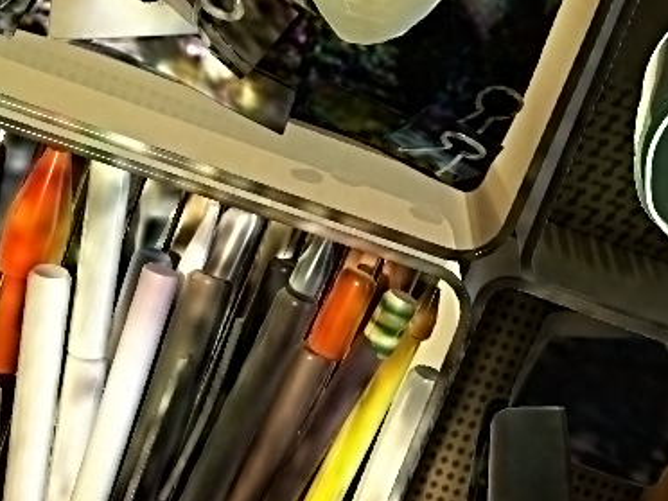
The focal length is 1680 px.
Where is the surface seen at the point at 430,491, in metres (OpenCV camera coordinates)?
(0.023, 0.058, 0.406)

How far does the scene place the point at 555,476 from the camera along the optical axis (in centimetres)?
14.5

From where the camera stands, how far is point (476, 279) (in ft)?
1.178

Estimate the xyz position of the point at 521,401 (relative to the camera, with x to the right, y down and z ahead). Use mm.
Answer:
(42, 33, 370)

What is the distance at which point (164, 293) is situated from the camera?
35.6cm

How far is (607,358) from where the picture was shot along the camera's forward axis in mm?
360

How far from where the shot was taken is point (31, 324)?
0.357 m

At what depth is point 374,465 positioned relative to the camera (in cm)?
35.9

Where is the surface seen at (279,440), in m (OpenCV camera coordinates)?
(-0.012, 0.041, 0.364)

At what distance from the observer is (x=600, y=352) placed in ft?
1.185

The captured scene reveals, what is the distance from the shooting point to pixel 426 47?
0.364 m

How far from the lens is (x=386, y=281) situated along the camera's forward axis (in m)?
0.378
